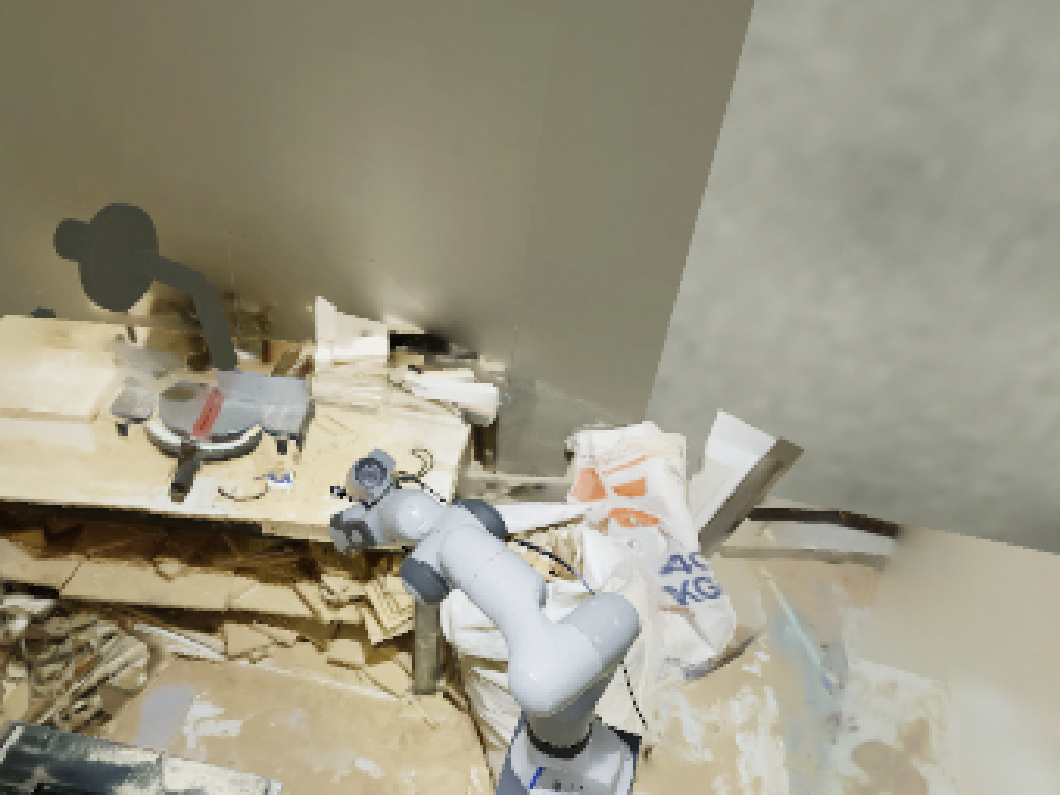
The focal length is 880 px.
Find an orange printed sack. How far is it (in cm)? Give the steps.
Location: (631, 469)
Edges: (615, 430), (683, 670)
Apparent size = √((683 − 615)² + (670 − 430)²) = 249 px
True size ≈ 76.0 cm
Depth = focal length × true size / apparent size = 880 × 76.0 / 249 = 268.6 cm
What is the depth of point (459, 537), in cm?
146.5
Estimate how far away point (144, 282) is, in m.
2.218
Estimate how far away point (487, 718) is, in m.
2.361
